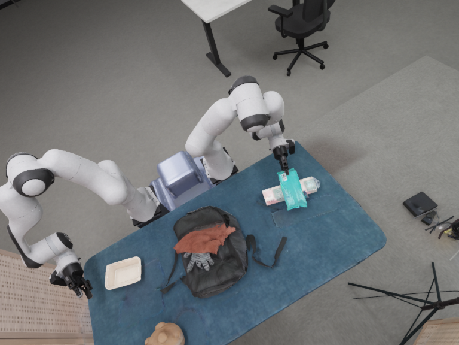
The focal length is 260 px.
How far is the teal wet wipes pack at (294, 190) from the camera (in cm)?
130.0
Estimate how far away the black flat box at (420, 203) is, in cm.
177.8
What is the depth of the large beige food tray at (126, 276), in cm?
137.2
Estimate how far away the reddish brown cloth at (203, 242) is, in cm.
133.9
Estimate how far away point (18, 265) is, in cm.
153.6
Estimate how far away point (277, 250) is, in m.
1.22
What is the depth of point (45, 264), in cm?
173.8
